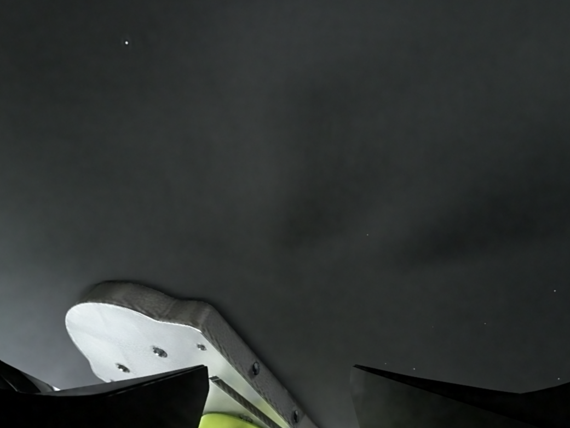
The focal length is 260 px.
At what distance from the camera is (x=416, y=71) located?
0.091 meters

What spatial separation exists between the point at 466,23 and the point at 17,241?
0.317 meters

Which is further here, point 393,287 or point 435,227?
point 393,287

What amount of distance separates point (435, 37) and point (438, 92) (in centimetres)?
1.7

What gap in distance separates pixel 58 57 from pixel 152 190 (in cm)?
7.4

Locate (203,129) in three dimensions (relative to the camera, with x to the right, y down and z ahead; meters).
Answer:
(-0.039, -0.040, 0.121)

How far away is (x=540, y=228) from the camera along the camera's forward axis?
0.109m

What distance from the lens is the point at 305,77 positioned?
0.100 m

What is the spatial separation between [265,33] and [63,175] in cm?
15.1

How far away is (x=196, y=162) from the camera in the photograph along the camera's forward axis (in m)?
0.131

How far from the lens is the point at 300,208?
0.429 feet

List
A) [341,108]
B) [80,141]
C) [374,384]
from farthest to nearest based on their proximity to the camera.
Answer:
1. [80,141]
2. [341,108]
3. [374,384]

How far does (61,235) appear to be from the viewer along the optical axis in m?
0.190

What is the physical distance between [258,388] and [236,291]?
87 mm

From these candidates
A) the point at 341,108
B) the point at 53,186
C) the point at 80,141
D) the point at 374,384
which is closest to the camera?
the point at 374,384

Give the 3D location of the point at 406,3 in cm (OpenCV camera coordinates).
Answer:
(3.9, -6.8, 8.2)

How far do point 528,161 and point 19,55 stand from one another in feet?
0.756

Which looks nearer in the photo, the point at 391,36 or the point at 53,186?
the point at 391,36

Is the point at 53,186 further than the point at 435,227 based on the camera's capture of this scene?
Yes

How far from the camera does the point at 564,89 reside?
0.085 m

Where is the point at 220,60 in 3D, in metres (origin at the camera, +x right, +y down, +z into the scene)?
(-0.026, -0.063, 0.103)

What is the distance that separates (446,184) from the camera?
0.109 m

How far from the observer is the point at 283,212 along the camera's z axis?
0.134m
